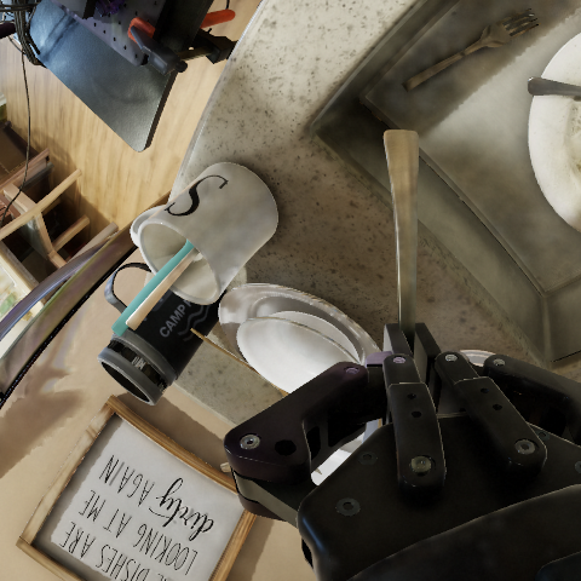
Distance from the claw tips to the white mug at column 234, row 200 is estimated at 18.9cm.
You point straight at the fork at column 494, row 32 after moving 12.9cm to the right and 25.4cm up.
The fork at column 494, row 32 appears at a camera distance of 25.8cm.
